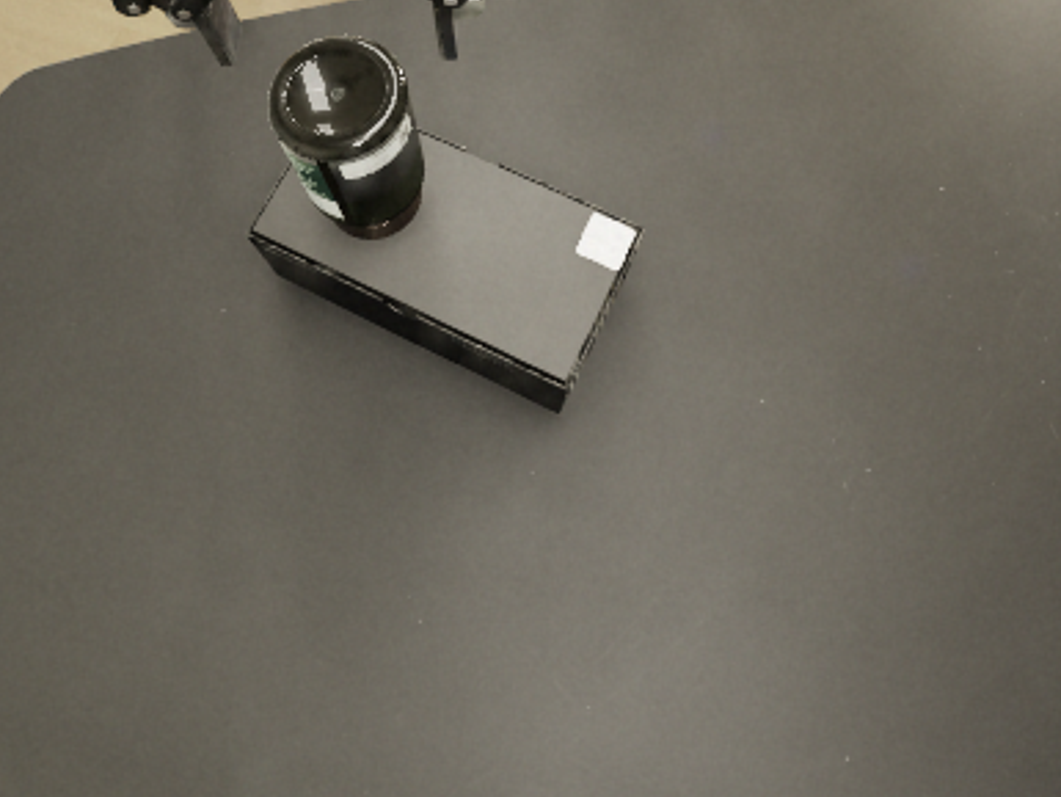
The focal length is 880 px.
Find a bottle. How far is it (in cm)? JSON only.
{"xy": [332, 103], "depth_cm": 38.1}
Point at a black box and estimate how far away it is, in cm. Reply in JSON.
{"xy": [524, 387], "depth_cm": 49.8}
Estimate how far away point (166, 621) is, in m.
0.51
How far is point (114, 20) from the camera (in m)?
1.54
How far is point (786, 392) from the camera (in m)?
0.51
